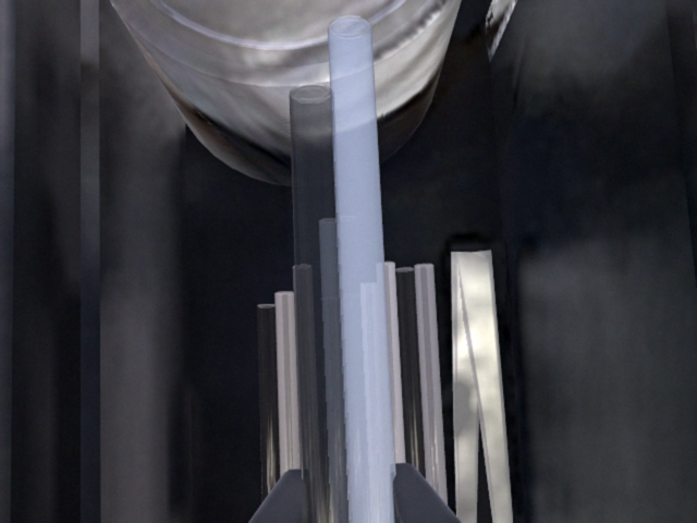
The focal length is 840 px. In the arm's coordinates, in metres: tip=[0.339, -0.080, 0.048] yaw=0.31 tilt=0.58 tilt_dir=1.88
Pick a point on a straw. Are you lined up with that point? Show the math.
Straw: pixel (358, 140)
Going straight down, the gripper lands at: (350, 438)
Gap right in the picture ≈ 0.004 m
Gap up in the picture ≈ 0.048 m
Picture right, in the arm's axes = (cos(yaw), sin(yaw)) = (cos(0.31), sin(0.31)) = (0.952, 0.305)
Picture up, in the arm's axes = (-sin(yaw), cos(yaw)) = (-0.305, 0.952)
Move = gap right × picture right + gap up × picture up = 0.004 × (0.952, 0.305) + 0.048 × (-0.305, 0.952) = (-0.011, 0.047) m
Target = tip + move = (0.339, -0.080) + (-0.011, 0.047) = (0.328, -0.033) m
Length of the move = √((-0.011)² + 0.047²) = 0.048 m
Lined up (within 0.02 m)? 0.048 ≥ 0.02, so no
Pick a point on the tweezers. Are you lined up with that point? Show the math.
Tweezers: pixel (479, 302)
Going straight down, the gripper lands at: (350, 438)
Gap right in the picture ≈ 0.043 m
Gap up in the picture ≈ 0.040 m
Picture right, in the arm's axes = (cos(yaw), sin(yaw)) = (cos(0.31), sin(0.31)) = (0.952, 0.305)
Picture up, in the arm's axes = (-sin(yaw), cos(yaw)) = (-0.305, 0.952)
Move = gap right × picture right + gap up × picture up = 0.043 × (0.952, 0.305) + 0.040 × (-0.305, 0.952) = (0.029, 0.051) m
Target = tip + move = (0.339, -0.080) + (0.029, 0.051) = (0.368, -0.029) m
Length of the move = √(0.029² + 0.051²) = 0.059 m
Lined up (within 0.02 m)? 0.059 ≥ 0.02, so no
